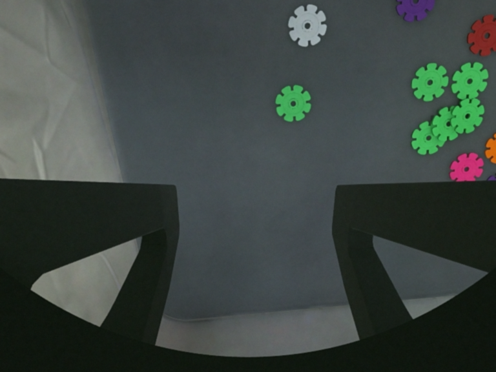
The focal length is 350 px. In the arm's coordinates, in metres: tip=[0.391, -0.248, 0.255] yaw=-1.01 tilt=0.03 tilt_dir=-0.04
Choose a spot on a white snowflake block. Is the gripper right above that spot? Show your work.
White snowflake block: pixel (313, 39)
Spot straight below the gripper: (245, 105)
Offset right in the image ≈ 0.058 m
Offset up in the image ≈ 0.055 m
Image right, in the arm's axes = (cos(yaw), sin(yaw)) = (cos(-1.01), sin(-1.01)) = (0.532, -0.847)
Image up, in the arm's axes = (-sin(yaw), cos(yaw)) = (0.847, 0.532)
Move = offset right × image right + offset up × image up = 0.058 × (0.532, -0.847) + 0.055 × (0.847, 0.532) = (0.077, -0.020) m
New position = tip + move = (0.391, -0.248) + (0.077, -0.020) = (0.468, -0.268) m
Length of the move = √(0.077² + (-0.020)²) = 0.080 m
Lined up (within 0.02 m)? 0.080 ≥ 0.02, so no
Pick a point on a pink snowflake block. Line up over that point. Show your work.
Pink snowflake block: pixel (460, 164)
Spot straight below the gripper: (245, 105)
Offset right in the image ≈ 0.208 m
Offset up in the image ≈ -0.055 m
Image right, in the arm's axes = (cos(yaw), sin(yaw)) = (cos(-1.01), sin(-1.01)) = (0.532, -0.847)
Image up, in the arm's axes = (-sin(yaw), cos(yaw)) = (0.847, 0.532)
Move = offset right × image right + offset up × image up = 0.208 × (0.532, -0.847) + (-0.055) × (0.847, 0.532) = (0.064, -0.205) m
New position = tip + move = (0.391, -0.248) + (0.064, -0.205) = (0.455, -0.453) m
Length of the move = √(0.064² + (-0.205)²) = 0.215 m
Already lined up (within 0.02 m)? 0.215 ≥ 0.02, so no
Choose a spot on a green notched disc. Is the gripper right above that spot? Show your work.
Green notched disc: pixel (426, 131)
Spot straight below the gripper: (245, 105)
Offset right in the image ≈ 0.168 m
Offset up in the image ≈ -0.023 m
Image right, in the arm's axes = (cos(yaw), sin(yaw)) = (cos(-1.01), sin(-1.01)) = (0.532, -0.847)
Image up, in the arm's axes = (-sin(yaw), cos(yaw)) = (0.847, 0.532)
Move = offset right × image right + offset up × image up = 0.168 × (0.532, -0.847) + (-0.023) × (0.847, 0.532) = (0.070, -0.155) m
New position = tip + move = (0.391, -0.248) + (0.070, -0.155) = (0.461, -0.403) m
Length of the move = √(0.070² + (-0.155)²) = 0.170 m
Lined up (within 0.02 m)? 0.170 ≥ 0.02, so no
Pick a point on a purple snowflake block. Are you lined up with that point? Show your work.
Purple snowflake block: pixel (407, 8)
Spot straight below the gripper: (245, 105)
Offset right in the image ≈ 0.134 m
Offset up in the image ≈ 0.080 m
Image right, in the arm's axes = (cos(yaw), sin(yaw)) = (cos(-1.01), sin(-1.01)) = (0.532, -0.847)
Image up, in the arm's axes = (-sin(yaw), cos(yaw)) = (0.847, 0.532)
Move = offset right × image right + offset up × image up = 0.134 × (0.532, -0.847) + 0.080 × (0.847, 0.532) = (0.139, -0.071) m
New position = tip + move = (0.391, -0.248) + (0.139, -0.071) = (0.530, -0.319) m
Length of the move = √(0.139² + (-0.071)²) = 0.156 m
Lined up (within 0.02 m)? 0.156 ≥ 0.02, so no
